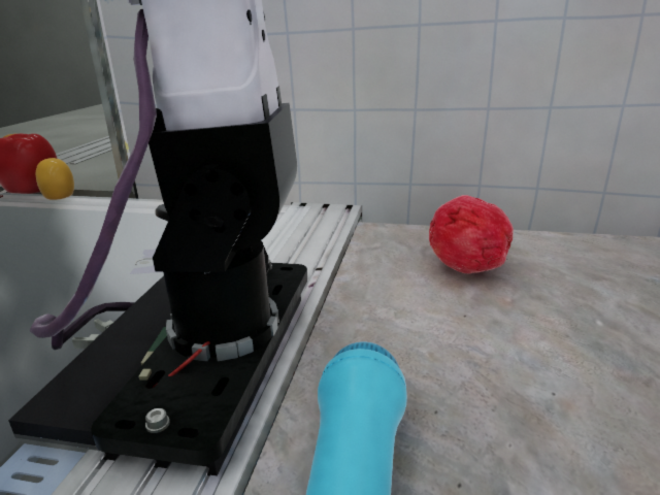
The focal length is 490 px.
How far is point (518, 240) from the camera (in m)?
0.492
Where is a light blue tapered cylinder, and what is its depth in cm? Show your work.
Pixel: (364, 378)
Edges: (319, 416), (398, 424)
Size in the image = √((398 − 319)² + (424 − 416)²) = 79 px
Real size ≈ 3.8 cm
Depth = focal length × real size ÷ size in the image = 490 × 3.8 ÷ 79 = 23.6 cm
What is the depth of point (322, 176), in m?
0.603
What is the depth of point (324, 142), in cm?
58.5
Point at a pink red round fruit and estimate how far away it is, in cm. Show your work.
Pixel: (475, 240)
Edges: (431, 222), (509, 248)
Size in the image = √((509 − 431)² + (248 − 222)²) = 82 px
Real size ≈ 7.0 cm
Depth = focal length × real size ÷ size in the image = 490 × 7.0 ÷ 82 = 41.8 cm
